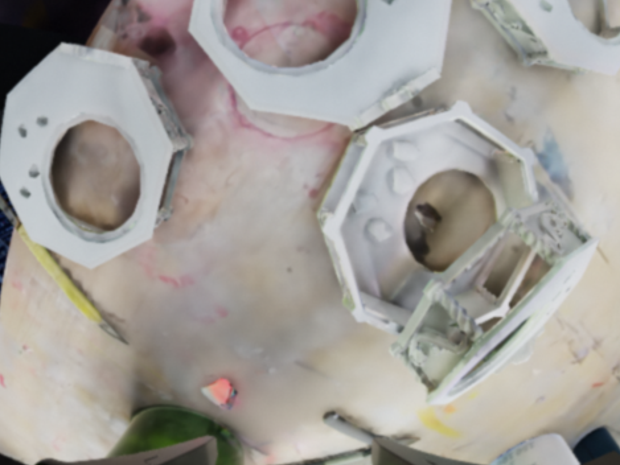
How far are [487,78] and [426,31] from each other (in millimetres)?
64

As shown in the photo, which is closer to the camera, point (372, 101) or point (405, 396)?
point (372, 101)

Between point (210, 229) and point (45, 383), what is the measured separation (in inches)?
10.31

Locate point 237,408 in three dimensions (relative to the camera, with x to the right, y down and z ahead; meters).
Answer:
(-0.059, 0.144, 0.259)

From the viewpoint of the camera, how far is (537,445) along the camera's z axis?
27.5cm

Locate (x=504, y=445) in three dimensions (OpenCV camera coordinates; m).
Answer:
(0.209, 0.228, 0.291)

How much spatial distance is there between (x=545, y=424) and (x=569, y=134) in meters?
0.30

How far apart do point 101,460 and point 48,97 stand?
6.75 inches

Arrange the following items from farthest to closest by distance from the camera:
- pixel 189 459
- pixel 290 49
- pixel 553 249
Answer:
pixel 290 49 → pixel 553 249 → pixel 189 459

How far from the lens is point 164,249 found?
211mm

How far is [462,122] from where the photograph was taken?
18.4 cm

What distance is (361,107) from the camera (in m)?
0.15

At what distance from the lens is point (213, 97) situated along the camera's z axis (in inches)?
7.08

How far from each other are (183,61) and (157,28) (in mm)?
27

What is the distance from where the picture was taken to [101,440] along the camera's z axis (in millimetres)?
288

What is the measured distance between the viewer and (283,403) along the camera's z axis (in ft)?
0.84

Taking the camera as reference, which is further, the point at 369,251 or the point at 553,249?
the point at 369,251

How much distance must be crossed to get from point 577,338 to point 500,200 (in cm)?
17.6

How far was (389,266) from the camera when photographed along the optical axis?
0.639 feet

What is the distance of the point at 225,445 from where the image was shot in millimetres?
246

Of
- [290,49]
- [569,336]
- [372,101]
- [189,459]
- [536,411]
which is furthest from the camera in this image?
[536,411]

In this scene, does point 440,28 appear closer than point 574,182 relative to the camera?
Yes

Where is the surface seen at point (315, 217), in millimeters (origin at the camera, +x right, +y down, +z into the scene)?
(3, -9, 204)
